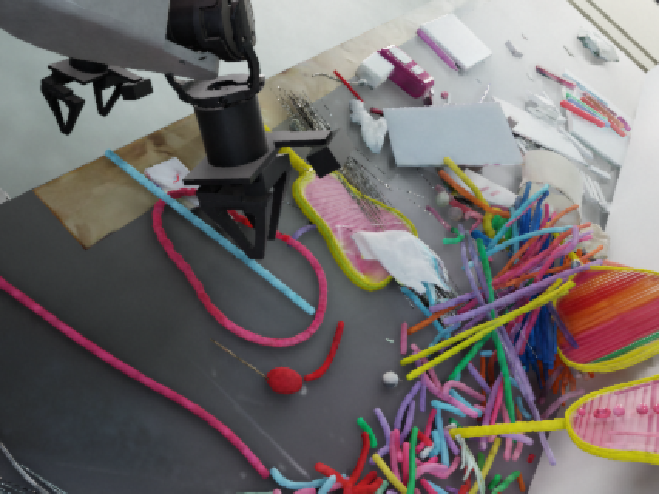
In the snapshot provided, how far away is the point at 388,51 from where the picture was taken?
1.214m

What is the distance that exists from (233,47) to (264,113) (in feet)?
1.131

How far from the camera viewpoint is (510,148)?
1088 mm

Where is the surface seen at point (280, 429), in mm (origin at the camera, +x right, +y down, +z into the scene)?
(-43, 160, 675)

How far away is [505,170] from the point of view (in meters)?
1.263

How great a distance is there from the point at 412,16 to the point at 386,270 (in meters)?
0.757

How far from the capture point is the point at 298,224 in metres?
0.870

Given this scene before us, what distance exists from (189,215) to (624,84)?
1578mm

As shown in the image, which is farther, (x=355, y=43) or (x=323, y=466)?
(x=355, y=43)

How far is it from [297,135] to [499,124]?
1.718ft

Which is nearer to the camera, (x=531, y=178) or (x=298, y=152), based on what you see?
(x=298, y=152)

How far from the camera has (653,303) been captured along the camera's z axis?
3.020 ft

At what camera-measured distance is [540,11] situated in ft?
6.488

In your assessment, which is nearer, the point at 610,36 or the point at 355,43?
the point at 355,43

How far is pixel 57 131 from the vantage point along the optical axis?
178.8 cm

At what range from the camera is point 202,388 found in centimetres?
65.7

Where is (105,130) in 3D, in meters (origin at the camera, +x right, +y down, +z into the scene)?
(-0.546, -0.284, 1.882)
